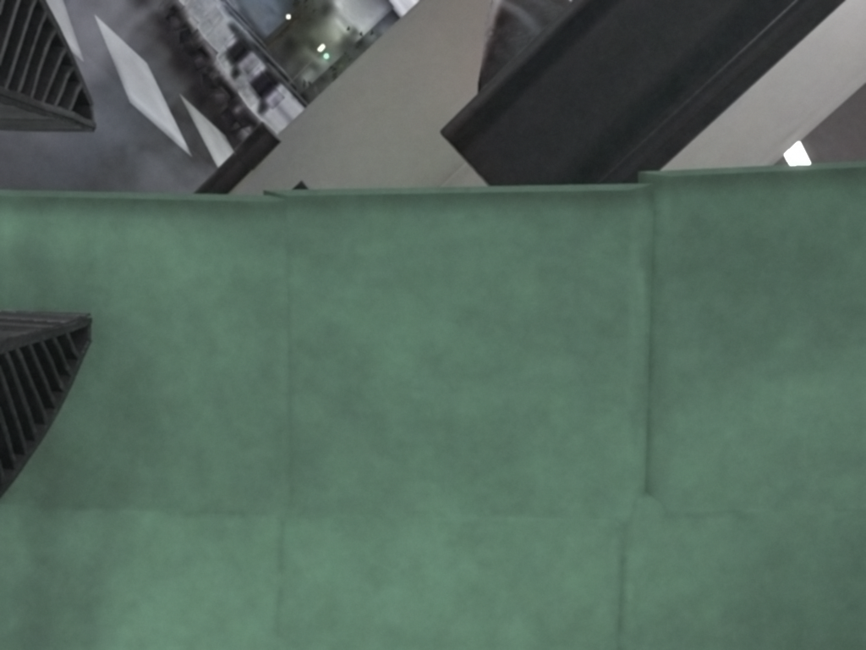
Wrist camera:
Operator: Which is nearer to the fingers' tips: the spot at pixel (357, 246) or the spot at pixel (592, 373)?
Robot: spot at pixel (357, 246)
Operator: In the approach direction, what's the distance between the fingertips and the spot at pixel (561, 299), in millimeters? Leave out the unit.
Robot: 32
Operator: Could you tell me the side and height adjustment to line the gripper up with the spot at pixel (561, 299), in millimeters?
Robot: 101 to the right, 16 down
